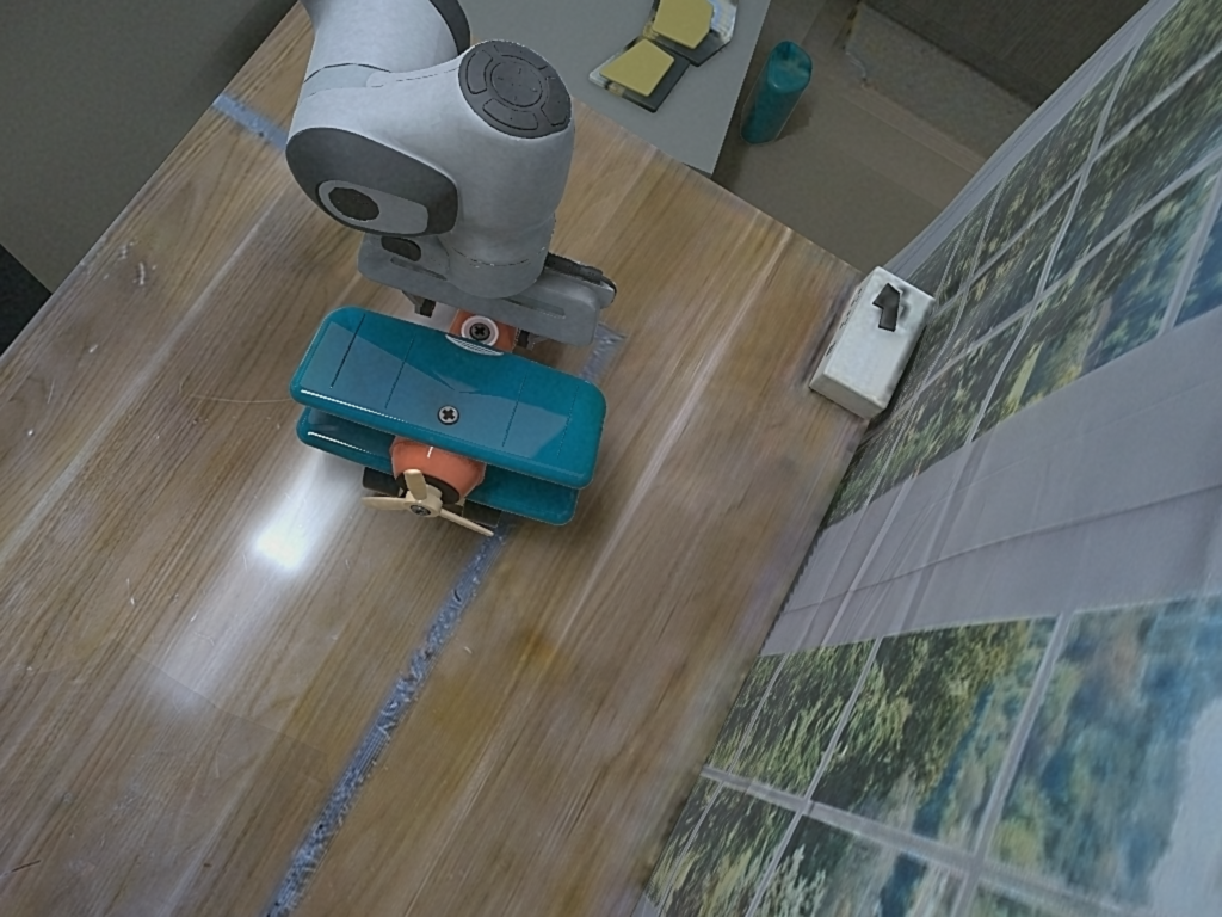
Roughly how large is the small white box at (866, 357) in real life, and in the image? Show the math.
Real size ≈ 14.5 cm
Edges: (842, 407), (905, 281)
Apparent size = sqrt((905 - 842)^2 + (407 - 281)^2) = 141 px
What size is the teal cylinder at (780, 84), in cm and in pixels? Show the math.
Real size ≈ 21.9 cm
Edges: (751, 144), (799, 47)
Apparent size = sqrt((799 - 751)^2 + (144 - 47)^2) = 108 px
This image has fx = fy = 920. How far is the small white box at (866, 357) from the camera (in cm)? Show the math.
Depth = focal length * real size / apparent size = 920 * 14.5 / 141 = 94.6 cm
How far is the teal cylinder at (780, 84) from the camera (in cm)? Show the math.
Depth = focal length * real size / apparent size = 920 * 21.9 / 108 = 186.6 cm
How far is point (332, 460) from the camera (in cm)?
86.2
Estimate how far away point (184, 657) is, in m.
0.80
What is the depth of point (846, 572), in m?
0.77
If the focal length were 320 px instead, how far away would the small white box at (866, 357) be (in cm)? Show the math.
Depth = focal length * real size / apparent size = 320 * 14.5 / 141 = 32.9 cm
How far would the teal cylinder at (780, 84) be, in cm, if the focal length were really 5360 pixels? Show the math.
Depth = focal length * real size / apparent size = 5360 * 21.9 / 108 = 1086.9 cm
